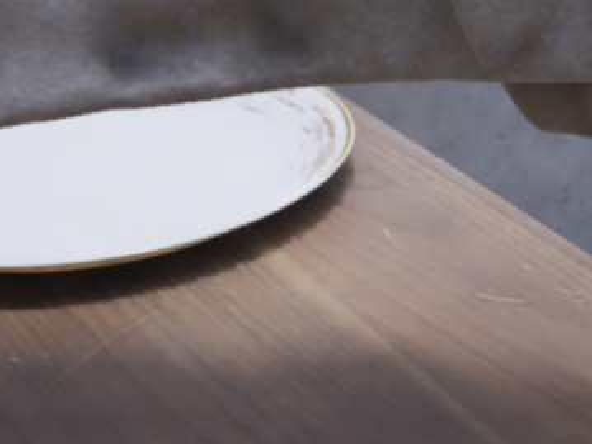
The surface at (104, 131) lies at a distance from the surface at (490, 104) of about 1.11m.
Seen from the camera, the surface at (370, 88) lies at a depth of 1.95m.
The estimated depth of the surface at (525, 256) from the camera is 0.78m.
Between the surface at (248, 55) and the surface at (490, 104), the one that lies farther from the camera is the surface at (490, 104).
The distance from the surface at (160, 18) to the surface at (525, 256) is 0.33m.
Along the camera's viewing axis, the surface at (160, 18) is 0.49m out.
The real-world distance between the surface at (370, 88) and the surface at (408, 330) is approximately 1.23m.
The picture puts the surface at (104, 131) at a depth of 0.95m.
